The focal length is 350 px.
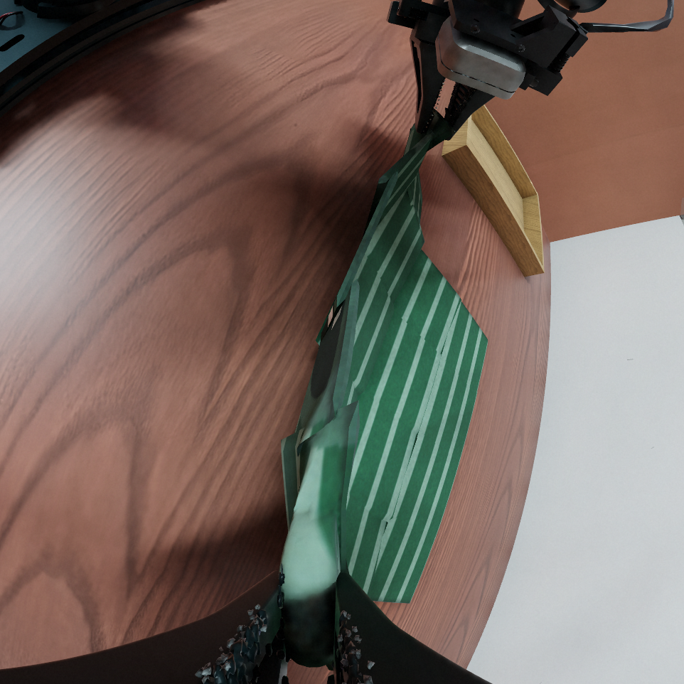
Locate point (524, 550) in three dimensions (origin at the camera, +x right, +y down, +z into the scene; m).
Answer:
(0.293, 0.332, 0.439)

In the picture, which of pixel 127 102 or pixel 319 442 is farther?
pixel 127 102

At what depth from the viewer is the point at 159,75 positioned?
0.166m

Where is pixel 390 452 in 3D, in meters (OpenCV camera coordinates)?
(0.038, 0.085, 0.260)

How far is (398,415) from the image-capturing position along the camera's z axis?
0.891ft

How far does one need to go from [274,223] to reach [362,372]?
119mm

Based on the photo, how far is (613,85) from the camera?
0.378 metres

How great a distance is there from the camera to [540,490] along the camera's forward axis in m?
0.482

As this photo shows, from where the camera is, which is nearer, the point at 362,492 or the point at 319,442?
the point at 319,442

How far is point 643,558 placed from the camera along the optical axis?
296 millimetres

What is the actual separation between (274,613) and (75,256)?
0.576 feet

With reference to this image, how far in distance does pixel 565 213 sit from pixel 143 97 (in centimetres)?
84.0

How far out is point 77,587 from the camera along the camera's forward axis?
11.1 centimetres

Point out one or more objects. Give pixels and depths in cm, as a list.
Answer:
- box (516, 207): 57.7 cm

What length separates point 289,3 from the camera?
0.251 m

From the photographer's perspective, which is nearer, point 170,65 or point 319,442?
point 319,442

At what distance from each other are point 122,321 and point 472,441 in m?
0.357

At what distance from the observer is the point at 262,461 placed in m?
0.198
